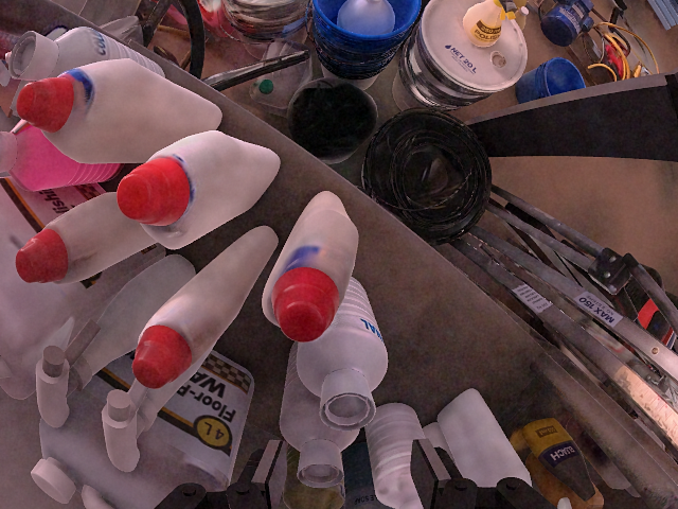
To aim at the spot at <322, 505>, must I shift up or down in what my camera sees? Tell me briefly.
Move down in the image.

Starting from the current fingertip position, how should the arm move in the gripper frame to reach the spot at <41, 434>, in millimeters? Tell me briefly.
270mm to the left, 62mm down and 35mm forward from the fingertips.

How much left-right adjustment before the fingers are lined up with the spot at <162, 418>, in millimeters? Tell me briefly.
My estimate is 186mm to the left.

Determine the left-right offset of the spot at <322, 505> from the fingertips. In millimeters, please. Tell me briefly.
26mm to the left, roughly.

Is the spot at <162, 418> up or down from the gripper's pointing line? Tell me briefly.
It's down in the gripper's frame.

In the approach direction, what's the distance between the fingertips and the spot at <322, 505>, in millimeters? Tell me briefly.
Looks like 197mm.

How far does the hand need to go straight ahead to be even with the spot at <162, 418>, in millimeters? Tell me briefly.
It's 136mm.

